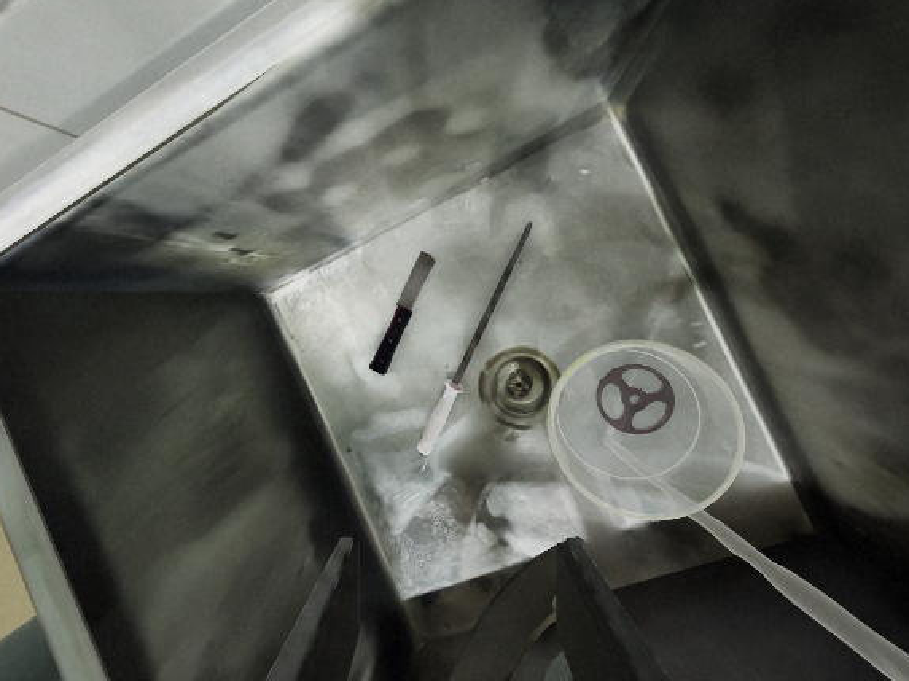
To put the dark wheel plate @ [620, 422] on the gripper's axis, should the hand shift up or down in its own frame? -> For pointing at the dark wheel plate @ [620, 422], the required vertical shift in the gripper's frame is down.
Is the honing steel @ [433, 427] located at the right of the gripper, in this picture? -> no
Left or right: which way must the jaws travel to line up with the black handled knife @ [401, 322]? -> For the black handled knife @ [401, 322], it's left.
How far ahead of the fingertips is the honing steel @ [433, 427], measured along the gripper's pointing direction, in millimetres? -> 384 mm from the fingertips.
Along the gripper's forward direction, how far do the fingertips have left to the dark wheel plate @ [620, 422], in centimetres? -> 35.1 cm.
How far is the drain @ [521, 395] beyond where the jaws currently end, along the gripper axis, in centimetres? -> 42.4 cm or so.
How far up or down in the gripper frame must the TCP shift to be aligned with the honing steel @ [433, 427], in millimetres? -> The up/down offset of the honing steel @ [433, 427] from the tool axis, in the end effector's frame, is 90 mm down.
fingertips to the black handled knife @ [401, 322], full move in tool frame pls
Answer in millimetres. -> You'd move 69 mm left, 67 mm up and 392 mm forward.
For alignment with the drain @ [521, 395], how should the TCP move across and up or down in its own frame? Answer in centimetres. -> Aligning the claw with the drain @ [521, 395] in the gripper's own frame takes 12.1 cm right and 5.3 cm down.
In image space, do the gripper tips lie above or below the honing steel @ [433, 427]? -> The gripper tips appear below the honing steel @ [433, 427] in the frame.
